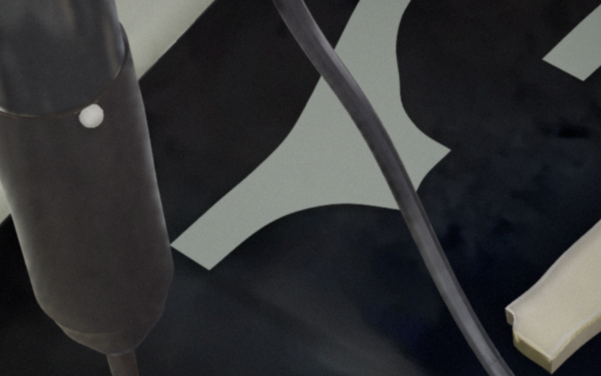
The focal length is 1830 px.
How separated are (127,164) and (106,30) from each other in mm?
46

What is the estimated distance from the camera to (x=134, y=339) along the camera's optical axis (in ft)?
1.73

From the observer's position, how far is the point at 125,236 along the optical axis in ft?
1.60

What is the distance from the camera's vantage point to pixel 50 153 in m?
0.45

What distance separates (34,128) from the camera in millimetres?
447

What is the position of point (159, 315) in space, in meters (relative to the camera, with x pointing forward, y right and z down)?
(0.530, -0.041, 0.037)

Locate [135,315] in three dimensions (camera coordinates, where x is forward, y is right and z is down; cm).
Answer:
(51.2, -4.6, 3.6)

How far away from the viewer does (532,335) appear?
2.049 feet

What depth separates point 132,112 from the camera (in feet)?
1.51

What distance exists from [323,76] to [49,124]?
71 millimetres

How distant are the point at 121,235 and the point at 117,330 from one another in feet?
0.13

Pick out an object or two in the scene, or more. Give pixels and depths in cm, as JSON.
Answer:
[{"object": "dark grey cable", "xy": [474, 334], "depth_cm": 55.5}]

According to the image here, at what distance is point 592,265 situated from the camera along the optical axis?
639 mm

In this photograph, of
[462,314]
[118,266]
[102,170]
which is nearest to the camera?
[102,170]

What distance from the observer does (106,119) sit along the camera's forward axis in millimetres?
452

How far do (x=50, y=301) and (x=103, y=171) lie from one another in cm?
6.1

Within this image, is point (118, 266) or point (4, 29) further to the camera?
point (118, 266)

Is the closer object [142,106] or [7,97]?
[7,97]
